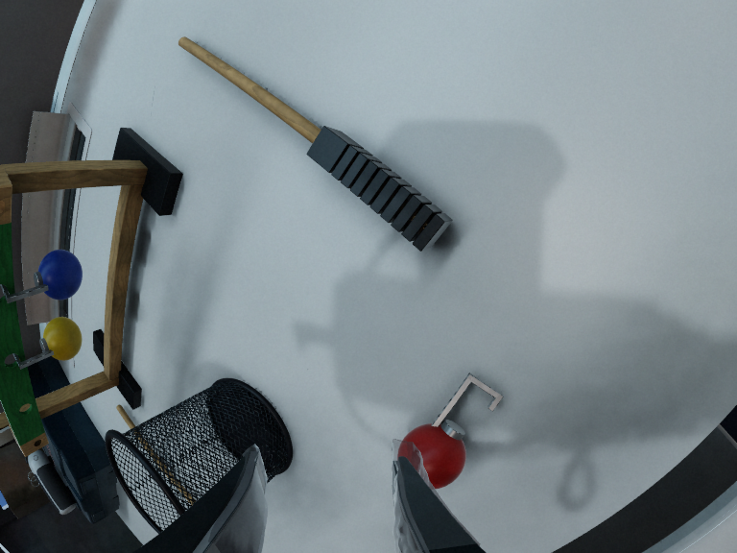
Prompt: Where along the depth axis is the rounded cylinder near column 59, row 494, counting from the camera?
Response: Its depth is about 42.0 cm.

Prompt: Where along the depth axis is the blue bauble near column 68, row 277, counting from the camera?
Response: Its depth is about 17.1 cm.

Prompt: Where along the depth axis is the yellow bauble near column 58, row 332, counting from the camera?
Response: Its depth is about 18.8 cm.

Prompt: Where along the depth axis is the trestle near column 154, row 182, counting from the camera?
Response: Its depth is about 21.9 cm.

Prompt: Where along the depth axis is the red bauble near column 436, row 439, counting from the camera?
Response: Its depth is about 14.9 cm.

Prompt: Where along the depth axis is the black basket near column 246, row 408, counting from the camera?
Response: Its depth is about 23.4 cm.

